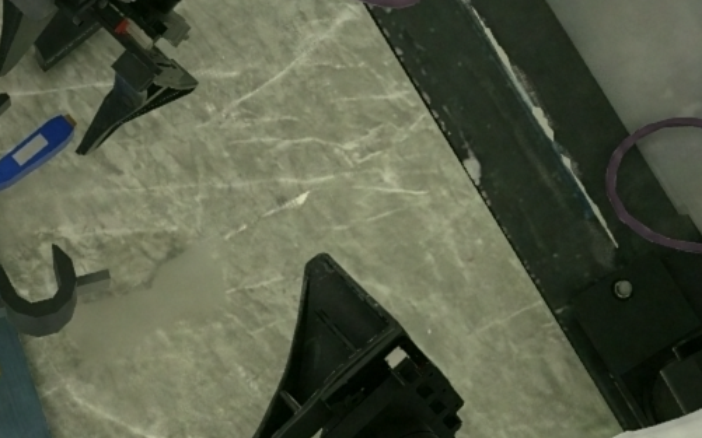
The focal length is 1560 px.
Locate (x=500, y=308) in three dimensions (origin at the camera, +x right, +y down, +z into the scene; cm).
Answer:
(10.3, 6.2, 107.4)

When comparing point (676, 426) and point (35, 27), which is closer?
point (676, 426)

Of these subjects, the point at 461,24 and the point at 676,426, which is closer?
the point at 676,426

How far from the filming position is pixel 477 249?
3.547 feet

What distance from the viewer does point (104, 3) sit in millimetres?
786

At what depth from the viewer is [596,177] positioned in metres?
1.105

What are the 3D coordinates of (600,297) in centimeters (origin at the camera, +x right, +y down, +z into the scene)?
(16.9, 5.3, 106.3)

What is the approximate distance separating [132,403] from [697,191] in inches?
16.74

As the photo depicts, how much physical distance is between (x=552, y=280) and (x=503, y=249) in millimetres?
40

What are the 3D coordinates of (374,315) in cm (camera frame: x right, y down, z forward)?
(1.2, 4.7, 76.0)

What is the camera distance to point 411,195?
108.3cm

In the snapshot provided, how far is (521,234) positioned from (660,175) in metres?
0.112

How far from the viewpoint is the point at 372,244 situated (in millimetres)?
1069

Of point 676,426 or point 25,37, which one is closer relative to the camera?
point 676,426

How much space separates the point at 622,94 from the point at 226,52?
28.5 centimetres

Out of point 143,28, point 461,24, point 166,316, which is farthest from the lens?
point 461,24

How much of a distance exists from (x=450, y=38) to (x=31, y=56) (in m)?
0.293

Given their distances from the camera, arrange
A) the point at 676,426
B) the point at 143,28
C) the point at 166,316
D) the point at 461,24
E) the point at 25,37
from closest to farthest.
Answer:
the point at 676,426 < the point at 143,28 < the point at 25,37 < the point at 166,316 < the point at 461,24

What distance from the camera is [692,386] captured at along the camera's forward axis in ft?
3.045

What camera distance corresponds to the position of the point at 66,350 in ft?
3.333

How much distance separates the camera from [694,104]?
1133 mm

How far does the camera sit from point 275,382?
1034 mm
